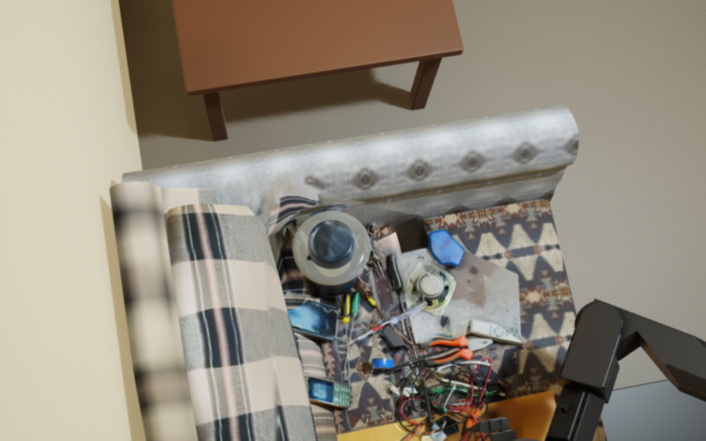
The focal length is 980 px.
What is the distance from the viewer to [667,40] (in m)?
2.827

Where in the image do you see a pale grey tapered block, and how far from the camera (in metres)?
(482, 328), 2.142 metres

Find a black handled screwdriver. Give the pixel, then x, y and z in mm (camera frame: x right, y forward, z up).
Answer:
(398, 278), at (99, 2158, -126)

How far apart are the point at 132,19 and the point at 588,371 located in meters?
1.636

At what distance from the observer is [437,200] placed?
2.137m

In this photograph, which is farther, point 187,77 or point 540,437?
point 187,77

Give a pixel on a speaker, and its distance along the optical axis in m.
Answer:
(431, 279), 2.145 m

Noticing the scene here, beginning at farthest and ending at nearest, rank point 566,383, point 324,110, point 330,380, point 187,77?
point 324,110
point 187,77
point 330,380
point 566,383

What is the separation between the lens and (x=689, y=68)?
280.9 cm

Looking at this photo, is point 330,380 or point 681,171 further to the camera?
point 681,171

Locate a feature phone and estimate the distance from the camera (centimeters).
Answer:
(315, 390), 204.4 centimeters

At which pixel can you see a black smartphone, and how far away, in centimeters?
(323, 326), 210.8 centimeters

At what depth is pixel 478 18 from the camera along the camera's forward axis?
2812 mm

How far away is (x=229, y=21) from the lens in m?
2.281

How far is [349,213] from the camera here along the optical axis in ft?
6.875

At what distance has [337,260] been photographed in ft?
6.427

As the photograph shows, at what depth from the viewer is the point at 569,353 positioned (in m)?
1.856

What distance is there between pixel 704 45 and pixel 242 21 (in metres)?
1.380

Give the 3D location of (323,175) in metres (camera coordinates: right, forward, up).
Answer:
(-0.058, 1.949, 0.089)

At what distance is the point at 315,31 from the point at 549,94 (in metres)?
0.805

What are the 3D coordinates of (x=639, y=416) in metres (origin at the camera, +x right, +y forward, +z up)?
(0.671, 2.306, -0.460)

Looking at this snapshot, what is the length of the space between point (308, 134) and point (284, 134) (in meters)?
0.066
